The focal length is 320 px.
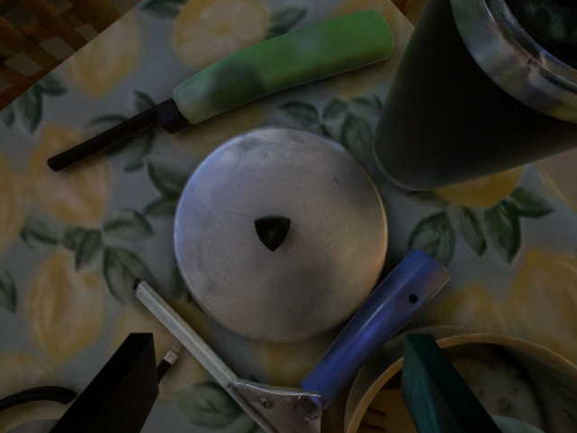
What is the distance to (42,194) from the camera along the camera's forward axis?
263 millimetres

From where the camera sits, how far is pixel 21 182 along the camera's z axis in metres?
0.265

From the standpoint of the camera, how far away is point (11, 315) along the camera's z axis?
25.6cm

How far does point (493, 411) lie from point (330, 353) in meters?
0.129

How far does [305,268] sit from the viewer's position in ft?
0.726

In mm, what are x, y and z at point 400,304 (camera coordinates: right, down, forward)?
(73, 58, 208)

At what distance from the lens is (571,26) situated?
9.2 cm

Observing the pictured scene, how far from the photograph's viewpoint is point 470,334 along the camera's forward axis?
181 mm

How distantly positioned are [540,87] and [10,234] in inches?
13.71

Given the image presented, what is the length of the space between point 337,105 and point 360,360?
0.188 metres

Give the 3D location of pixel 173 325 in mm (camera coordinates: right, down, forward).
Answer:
(-86, 82, 239)

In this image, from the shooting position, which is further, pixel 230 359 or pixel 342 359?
pixel 230 359

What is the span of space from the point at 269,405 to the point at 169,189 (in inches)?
6.99

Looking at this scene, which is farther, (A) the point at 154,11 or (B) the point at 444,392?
(A) the point at 154,11

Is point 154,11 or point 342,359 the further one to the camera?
point 154,11

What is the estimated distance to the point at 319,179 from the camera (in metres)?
0.226

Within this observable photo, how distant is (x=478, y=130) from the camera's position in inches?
4.50
